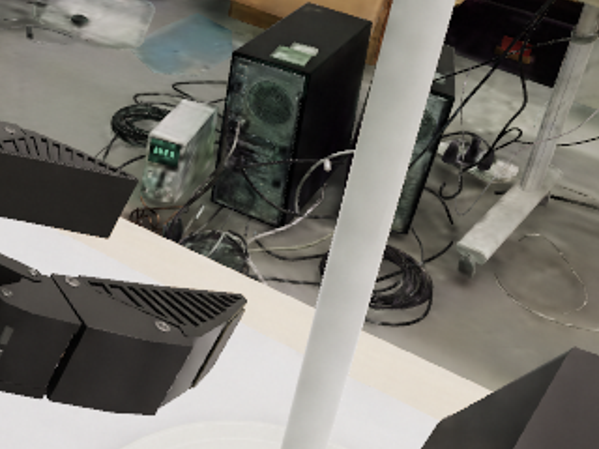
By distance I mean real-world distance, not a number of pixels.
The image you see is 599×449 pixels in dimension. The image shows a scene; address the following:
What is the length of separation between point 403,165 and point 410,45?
0.044 m

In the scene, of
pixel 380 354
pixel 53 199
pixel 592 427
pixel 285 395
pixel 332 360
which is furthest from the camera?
pixel 380 354

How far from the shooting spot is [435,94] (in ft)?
6.122

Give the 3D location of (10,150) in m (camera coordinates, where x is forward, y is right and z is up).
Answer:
(0.322, -0.101, 0.025)

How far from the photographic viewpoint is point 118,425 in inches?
21.00

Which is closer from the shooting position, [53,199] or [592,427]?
[592,427]

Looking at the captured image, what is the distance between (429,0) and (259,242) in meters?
1.610

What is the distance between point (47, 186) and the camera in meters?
0.334

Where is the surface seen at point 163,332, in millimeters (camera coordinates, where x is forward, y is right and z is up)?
(261, -37, -29)

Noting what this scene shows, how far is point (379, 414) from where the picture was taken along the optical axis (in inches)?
23.14

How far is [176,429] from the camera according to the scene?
1.714 ft

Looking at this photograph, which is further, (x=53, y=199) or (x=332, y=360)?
(x=332, y=360)

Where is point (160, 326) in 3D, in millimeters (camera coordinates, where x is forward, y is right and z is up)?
(262, -38, -28)

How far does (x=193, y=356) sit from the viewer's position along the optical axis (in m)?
0.276

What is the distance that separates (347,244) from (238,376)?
26.6 cm

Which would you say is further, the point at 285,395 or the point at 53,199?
the point at 285,395

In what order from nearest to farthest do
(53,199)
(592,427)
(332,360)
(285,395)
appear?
(592,427) → (53,199) → (332,360) → (285,395)

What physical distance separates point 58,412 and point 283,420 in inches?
5.11

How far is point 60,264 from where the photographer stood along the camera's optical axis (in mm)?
647

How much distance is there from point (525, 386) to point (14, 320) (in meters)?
0.135

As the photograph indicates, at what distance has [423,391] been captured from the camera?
648mm

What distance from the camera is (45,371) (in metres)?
0.244

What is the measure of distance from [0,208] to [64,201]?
2.5cm
